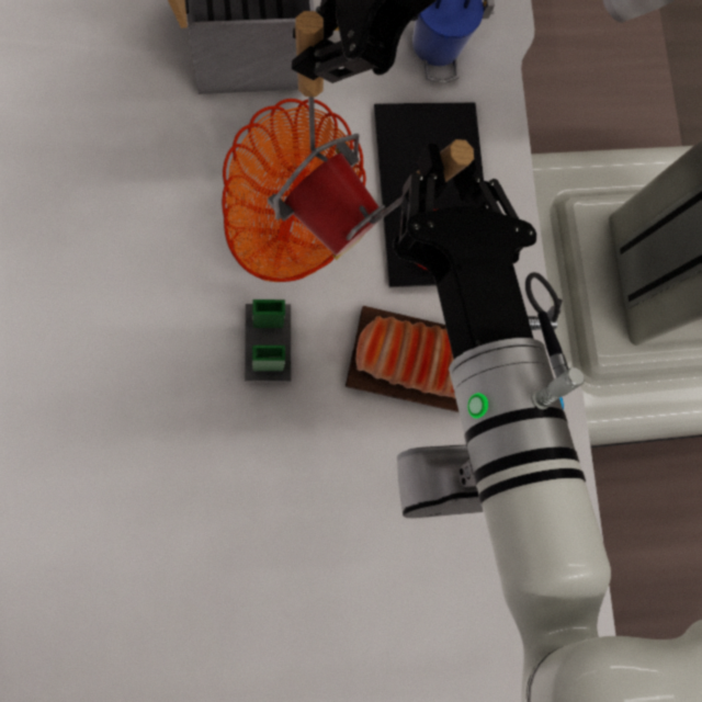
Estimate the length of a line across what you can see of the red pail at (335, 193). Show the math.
Physical size ≈ 8.1 cm
Opposite edges: (302, 162), (371, 227)
Size in pixels = √((371 − 302)² + (227 − 162)²) = 95 px
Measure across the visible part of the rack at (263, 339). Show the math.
Physical size ≈ 4.3 cm
Opposite edges: (245, 340), (290, 340)
Size in pixels = 290 − 245 = 45 px
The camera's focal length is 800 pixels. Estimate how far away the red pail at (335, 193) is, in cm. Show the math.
Distance = focal length × physical size ÷ size in pixels = 800 × 8.1 ÷ 95 = 68.2 cm
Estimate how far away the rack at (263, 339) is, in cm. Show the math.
Distance = focal length × physical size ÷ size in pixels = 800 × 4.3 ÷ 45 = 76.4 cm
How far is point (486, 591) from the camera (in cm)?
76.0
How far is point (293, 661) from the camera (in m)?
0.729
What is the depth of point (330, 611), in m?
0.741
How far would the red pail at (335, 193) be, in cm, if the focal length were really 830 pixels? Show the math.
Distance = focal length × physical size ÷ size in pixels = 830 × 8.1 ÷ 95 = 70.8 cm
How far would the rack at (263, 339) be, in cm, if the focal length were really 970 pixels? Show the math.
Distance = focal length × physical size ÷ size in pixels = 970 × 4.3 ÷ 45 = 92.7 cm
